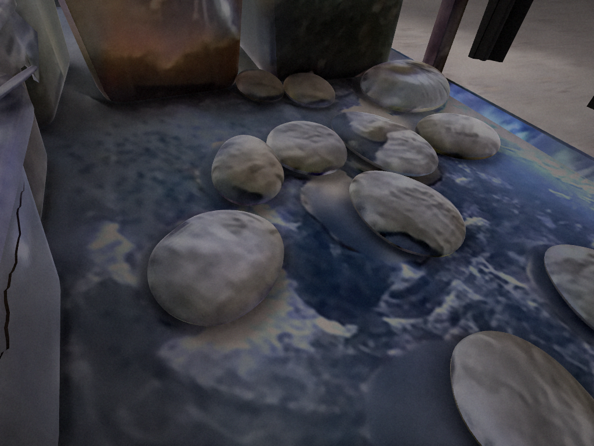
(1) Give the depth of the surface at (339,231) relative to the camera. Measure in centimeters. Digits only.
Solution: 29.8
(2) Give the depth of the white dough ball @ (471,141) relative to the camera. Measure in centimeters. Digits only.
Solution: 37.9
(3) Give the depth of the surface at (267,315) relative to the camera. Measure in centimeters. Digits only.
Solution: 23.8
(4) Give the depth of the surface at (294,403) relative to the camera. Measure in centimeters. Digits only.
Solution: 20.1
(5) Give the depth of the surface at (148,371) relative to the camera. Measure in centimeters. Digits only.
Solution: 20.5
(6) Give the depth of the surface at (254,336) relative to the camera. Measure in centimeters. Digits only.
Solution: 22.6
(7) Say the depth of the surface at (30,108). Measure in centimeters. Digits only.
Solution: 16.0
